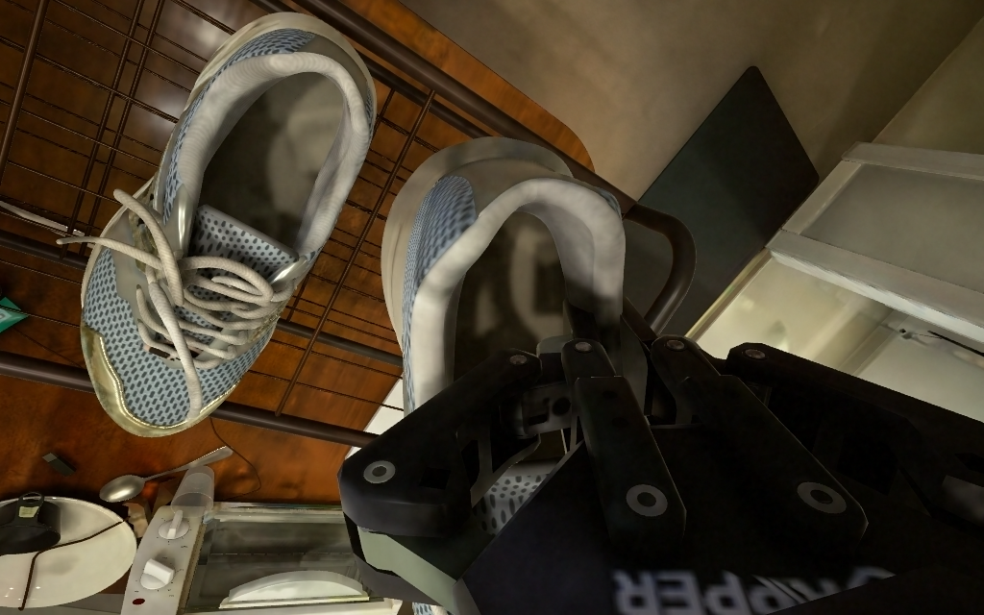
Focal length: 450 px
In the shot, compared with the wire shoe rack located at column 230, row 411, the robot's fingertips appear higher.
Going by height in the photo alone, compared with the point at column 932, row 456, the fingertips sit higher.
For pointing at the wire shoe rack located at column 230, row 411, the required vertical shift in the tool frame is down.
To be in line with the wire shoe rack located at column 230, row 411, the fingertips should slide 24 cm left.
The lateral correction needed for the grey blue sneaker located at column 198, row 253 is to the left.
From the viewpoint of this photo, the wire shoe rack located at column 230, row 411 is 34 cm away.
